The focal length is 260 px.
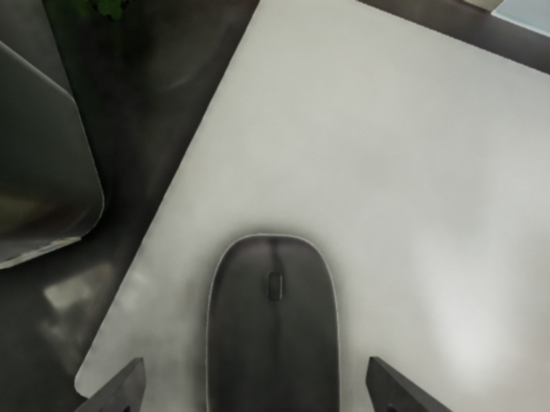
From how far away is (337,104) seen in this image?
0.142 meters

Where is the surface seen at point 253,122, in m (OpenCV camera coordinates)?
(-0.013, -0.044, 0.137)

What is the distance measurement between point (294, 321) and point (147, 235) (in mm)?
82

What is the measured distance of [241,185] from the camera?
133 mm

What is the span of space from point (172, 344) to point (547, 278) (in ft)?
0.608

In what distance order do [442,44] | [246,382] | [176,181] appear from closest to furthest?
[246,382], [176,181], [442,44]

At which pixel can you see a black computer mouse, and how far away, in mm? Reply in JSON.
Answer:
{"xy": [295, 344], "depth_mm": 105}

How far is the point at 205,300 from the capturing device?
12.6cm

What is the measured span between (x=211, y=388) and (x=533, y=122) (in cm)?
20.1

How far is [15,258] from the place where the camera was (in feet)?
0.371

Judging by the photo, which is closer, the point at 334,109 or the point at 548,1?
the point at 334,109

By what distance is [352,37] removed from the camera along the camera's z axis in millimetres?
147

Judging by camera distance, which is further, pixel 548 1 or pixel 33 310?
pixel 548 1

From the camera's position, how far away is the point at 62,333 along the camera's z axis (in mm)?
135

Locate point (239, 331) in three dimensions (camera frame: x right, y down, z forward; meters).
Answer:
(-0.016, 0.051, 0.103)

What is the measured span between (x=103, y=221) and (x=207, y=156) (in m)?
0.077

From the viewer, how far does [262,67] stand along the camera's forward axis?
0.459ft

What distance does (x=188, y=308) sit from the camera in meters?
0.124
